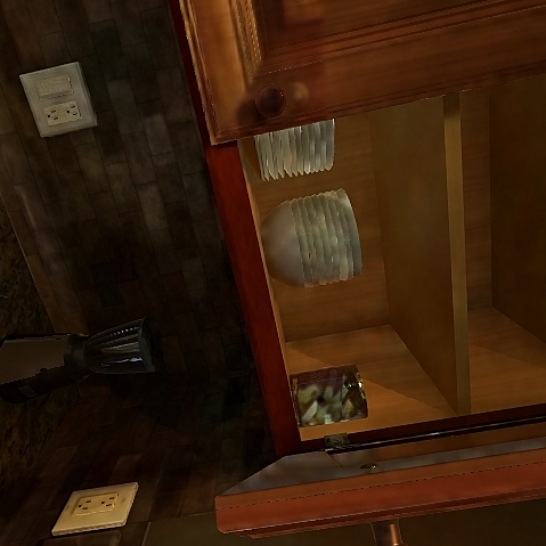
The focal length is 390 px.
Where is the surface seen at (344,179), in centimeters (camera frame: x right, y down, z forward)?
(14.5, -19.2, 79.8)

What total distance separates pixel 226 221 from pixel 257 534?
33.6cm

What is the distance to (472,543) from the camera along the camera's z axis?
490 millimetres

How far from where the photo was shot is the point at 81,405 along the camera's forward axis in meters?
0.919

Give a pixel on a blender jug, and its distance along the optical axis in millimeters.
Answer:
(129, 357), 697 millimeters

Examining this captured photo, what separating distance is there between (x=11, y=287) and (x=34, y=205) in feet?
0.590

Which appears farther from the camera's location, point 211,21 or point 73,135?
point 73,135

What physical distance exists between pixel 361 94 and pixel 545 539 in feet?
1.832

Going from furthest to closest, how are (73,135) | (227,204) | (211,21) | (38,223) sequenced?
(38,223) > (73,135) > (227,204) > (211,21)

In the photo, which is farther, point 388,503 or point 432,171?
point 432,171

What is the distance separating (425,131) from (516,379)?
0.438m

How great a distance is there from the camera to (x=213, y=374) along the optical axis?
3.102 ft

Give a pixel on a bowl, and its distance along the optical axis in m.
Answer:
(283, 225), 0.610 m

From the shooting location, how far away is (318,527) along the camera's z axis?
0.548 ft

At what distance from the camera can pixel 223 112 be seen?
0.394 m

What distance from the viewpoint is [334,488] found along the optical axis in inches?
6.38

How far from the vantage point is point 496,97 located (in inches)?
29.05

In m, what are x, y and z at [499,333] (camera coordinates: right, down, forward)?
(0.451, 0.120, 0.796)

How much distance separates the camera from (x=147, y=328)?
0.726m
